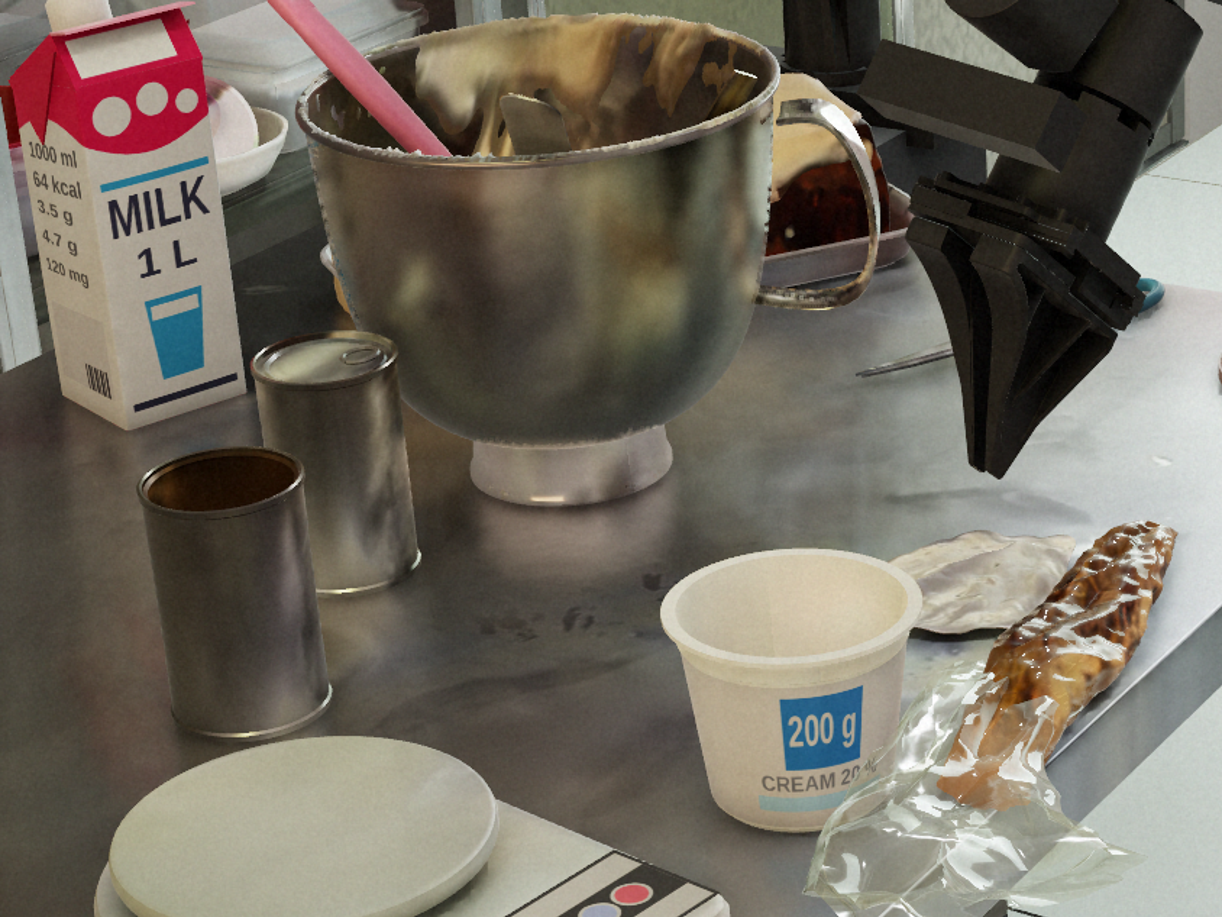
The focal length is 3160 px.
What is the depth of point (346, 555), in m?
1.403
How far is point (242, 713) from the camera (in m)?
1.287
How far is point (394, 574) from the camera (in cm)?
141.8
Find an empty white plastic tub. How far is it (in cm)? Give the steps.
Pixel: (833, 622)
Edge pixels: (695, 717), (904, 656)
Apparent size = sqrt((904 - 695)^2 + (717 - 656)^2) = 218 px
True size: about 8.3 cm
Distance from the camera = focal length * true size / apparent size = 3160 * 8.3 / 218 = 120.3 cm
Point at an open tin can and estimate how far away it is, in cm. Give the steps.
Pixel: (259, 585)
Edge pixels: (215, 447), (260, 740)
Apparent size = sqrt((260 - 215)^2 + (740 - 447)^2) = 296 px
True size: about 12.3 cm
Distance from the camera = focal length * true size / apparent size = 3160 * 12.3 / 296 = 131.3 cm
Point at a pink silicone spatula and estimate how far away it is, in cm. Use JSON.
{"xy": [404, 132], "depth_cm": 147.9}
